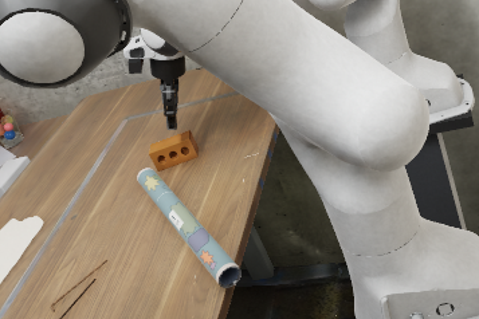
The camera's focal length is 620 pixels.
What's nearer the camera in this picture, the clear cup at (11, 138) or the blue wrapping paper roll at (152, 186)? The blue wrapping paper roll.
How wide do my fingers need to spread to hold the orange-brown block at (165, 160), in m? 0.06 metres.
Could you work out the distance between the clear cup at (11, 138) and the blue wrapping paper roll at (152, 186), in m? 0.89 metres.
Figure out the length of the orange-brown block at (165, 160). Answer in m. 0.11 metres.
